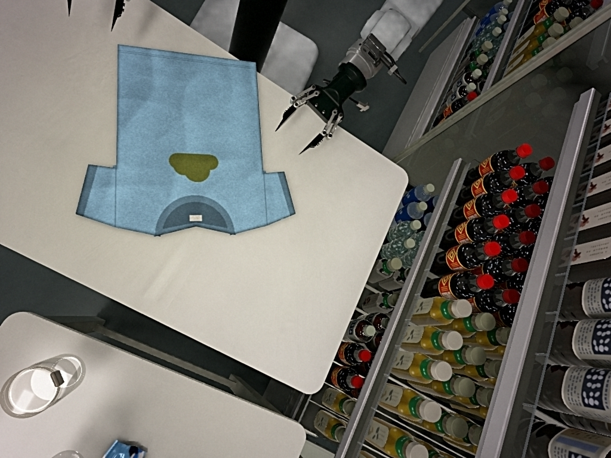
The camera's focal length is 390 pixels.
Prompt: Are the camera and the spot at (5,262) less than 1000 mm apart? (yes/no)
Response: No.

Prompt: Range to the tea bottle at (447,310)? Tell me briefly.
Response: Approximately 829 mm.

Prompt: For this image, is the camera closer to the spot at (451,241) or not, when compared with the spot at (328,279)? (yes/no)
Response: No.

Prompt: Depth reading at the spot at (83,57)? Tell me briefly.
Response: Around 776 mm.

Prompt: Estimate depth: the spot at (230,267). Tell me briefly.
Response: Somewhere near 783 mm.

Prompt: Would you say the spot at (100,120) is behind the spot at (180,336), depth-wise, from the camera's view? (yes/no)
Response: No.

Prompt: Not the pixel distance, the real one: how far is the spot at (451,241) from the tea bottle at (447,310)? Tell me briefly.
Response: Approximately 226 mm.

